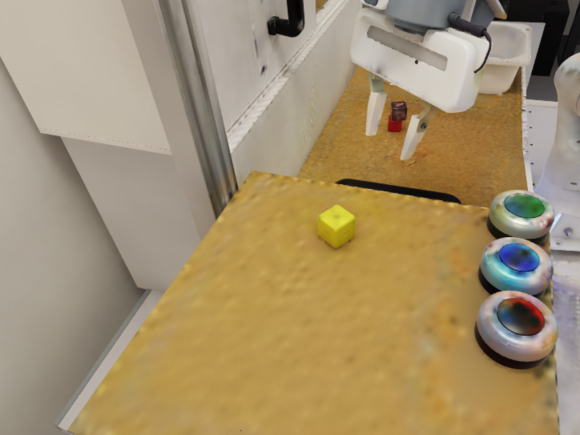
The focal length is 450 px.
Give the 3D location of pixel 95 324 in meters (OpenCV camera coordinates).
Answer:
(-0.459, 0.252, 1.069)

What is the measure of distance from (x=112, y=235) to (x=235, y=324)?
1.921ft

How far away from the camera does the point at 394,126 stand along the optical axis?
1.108 meters

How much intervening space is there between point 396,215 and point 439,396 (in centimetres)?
24.7

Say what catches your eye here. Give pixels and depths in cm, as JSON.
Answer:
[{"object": "yellow block", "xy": [336, 230], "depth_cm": 54.6}, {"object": "green-topped push button", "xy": [506, 226], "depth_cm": 52.9}, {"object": "green push button lens", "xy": [514, 207], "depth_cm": 53.5}, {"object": "blue-topped push button", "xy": [493, 267], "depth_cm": 47.8}, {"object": "blue push button lens", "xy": [508, 254], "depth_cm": 48.4}]

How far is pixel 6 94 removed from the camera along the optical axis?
758mm

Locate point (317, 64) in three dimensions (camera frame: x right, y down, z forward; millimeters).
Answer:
(64, -351, 1026)

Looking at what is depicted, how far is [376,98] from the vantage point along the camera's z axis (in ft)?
2.014

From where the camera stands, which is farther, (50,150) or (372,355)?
(50,150)

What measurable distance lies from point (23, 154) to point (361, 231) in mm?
627

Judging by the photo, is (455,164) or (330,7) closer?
(455,164)

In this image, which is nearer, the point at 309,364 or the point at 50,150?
the point at 309,364

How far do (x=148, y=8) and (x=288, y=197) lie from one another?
303 millimetres

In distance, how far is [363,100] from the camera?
124.6cm

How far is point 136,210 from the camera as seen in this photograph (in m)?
0.885

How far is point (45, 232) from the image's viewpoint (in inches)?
34.79

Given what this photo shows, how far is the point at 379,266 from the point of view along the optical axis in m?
0.542

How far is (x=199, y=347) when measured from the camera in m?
0.486
